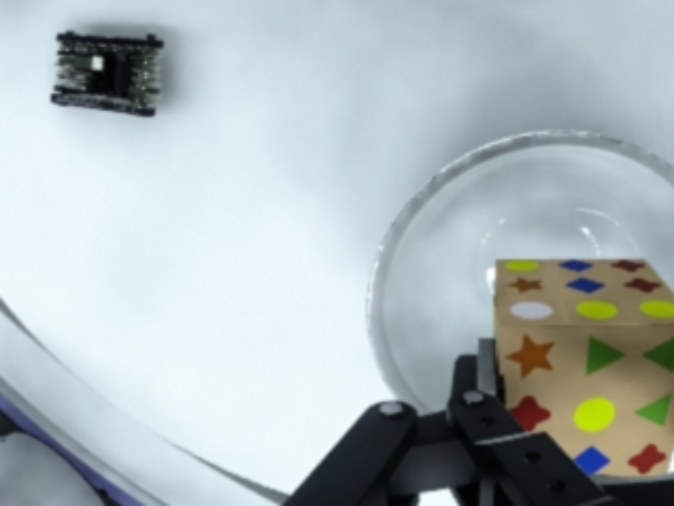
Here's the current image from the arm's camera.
> Need depth of the point at (487, 381) from the camera. I need it in cm. A rough figure will do. Leave out the unit.
12
> For this image, is the point at (13, 256) less than 70 cm away from the camera? (yes/no)
yes
> Work out how much farther the point at (636, 47) lies from the camera than the point at (632, 288) does. I need it in cm. A rough figure will do. Leave out the unit.
8
> How far away does the point at (300, 441) sit from the point where this was shot in cm? A rough figure will do. Leave out the unit.
34
> Compute the depth of the point at (337, 60) in camera coordinates. I need it in cm. A rough figure will do. Leave out the unit.
26
> depth from camera for the point at (232, 107)
I need it in cm. A rough figure will do. Leave out the unit.
28
> Report the point-to-point distance between the point at (487, 381) and the point at (13, 256). I need it in cm. A rough figure will do. Leave out the unit.
38
